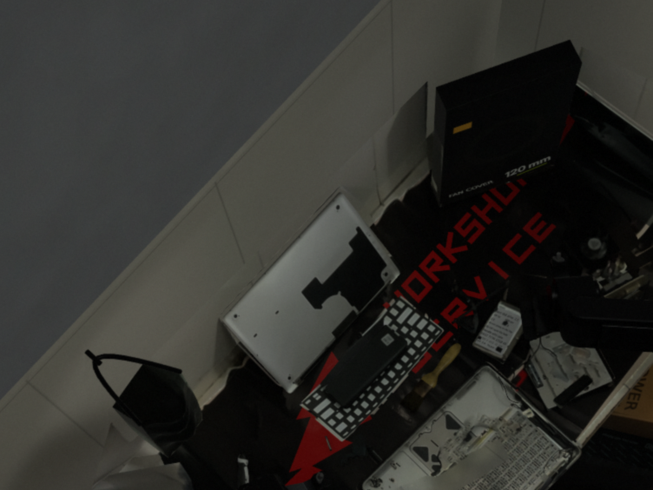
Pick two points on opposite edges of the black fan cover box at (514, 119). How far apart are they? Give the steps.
Actual size ≈ 25.6 cm
Edges: (432, 149), (572, 99)
Apparent size = √((572 − 432)² + (149 − 99)²) = 149 px
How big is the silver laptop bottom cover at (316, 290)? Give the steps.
Actual size ≈ 33.3 cm
Edges: (255, 357), (372, 231)
Apparent size = √((372 − 255)² + (357 − 231)²) = 172 px
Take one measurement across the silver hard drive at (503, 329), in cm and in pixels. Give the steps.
Actual size ≈ 11.1 cm
Edges: (487, 355), (517, 307)
Apparent size = √((517 − 487)² + (355 − 307)²) = 57 px
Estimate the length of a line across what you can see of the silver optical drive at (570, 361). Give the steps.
Actual size ≈ 13.2 cm
Edges: (530, 380), (595, 350)
Apparent size = √((595 − 530)² + (380 − 350)²) = 72 px
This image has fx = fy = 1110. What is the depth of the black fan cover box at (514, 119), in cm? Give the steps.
Distance from the camera = focal length × actual size ÷ apparent size = 1110 × 25.6 ÷ 149 = 190.7 cm
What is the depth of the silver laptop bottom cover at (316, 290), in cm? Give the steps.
Distance from the camera = focal length × actual size ÷ apparent size = 1110 × 33.3 ÷ 172 = 214.9 cm
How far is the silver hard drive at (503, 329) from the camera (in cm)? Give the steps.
Distance from the camera = focal length × actual size ÷ apparent size = 1110 × 11.1 ÷ 57 = 216.2 cm
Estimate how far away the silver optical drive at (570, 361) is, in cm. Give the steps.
Distance from the camera = focal length × actual size ÷ apparent size = 1110 × 13.2 ÷ 72 = 203.5 cm
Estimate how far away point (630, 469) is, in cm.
225.5
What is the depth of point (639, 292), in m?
2.07
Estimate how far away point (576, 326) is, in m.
1.71
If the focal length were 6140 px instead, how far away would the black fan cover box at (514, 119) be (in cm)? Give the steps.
Distance from the camera = focal length × actual size ÷ apparent size = 6140 × 25.6 ÷ 149 = 1054.9 cm
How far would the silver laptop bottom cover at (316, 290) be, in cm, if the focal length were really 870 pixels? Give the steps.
Distance from the camera = focal length × actual size ÷ apparent size = 870 × 33.3 ÷ 172 = 168.4 cm
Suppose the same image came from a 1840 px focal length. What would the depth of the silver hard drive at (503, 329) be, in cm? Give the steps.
Distance from the camera = focal length × actual size ÷ apparent size = 1840 × 11.1 ÷ 57 = 358.3 cm
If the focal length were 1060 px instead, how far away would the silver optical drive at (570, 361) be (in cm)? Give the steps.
Distance from the camera = focal length × actual size ÷ apparent size = 1060 × 13.2 ÷ 72 = 194.3 cm
